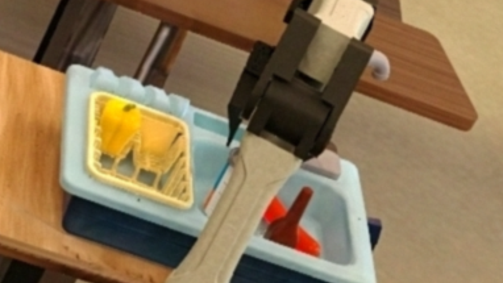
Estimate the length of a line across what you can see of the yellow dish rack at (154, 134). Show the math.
True size ≈ 13.1 cm
Opposite edges: (86, 131), (190, 166)
Size in pixels = √((190 - 86)² + (166 - 131)²) = 110 px
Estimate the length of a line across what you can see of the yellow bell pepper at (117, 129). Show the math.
True size ≈ 6.5 cm
Opposite edges: (111, 153), (126, 102)
Size in pixels = √((126 - 111)² + (153 - 102)²) = 53 px
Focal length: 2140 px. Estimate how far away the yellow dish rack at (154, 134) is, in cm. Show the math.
Depth = focal length · true size / size in pixels = 2140 · 13.1 / 110 = 254.9 cm
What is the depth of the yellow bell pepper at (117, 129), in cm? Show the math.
Depth = focal length · true size / size in pixels = 2140 · 6.5 / 53 = 262.5 cm
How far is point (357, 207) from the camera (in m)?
2.660
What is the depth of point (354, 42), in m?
2.169
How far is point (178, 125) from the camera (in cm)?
260.3
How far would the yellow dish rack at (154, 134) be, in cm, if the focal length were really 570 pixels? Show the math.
Depth = focal length · true size / size in pixels = 570 · 13.1 / 110 = 67.9 cm
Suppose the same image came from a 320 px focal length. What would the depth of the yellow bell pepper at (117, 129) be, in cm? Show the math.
Depth = focal length · true size / size in pixels = 320 · 6.5 / 53 = 39.2 cm
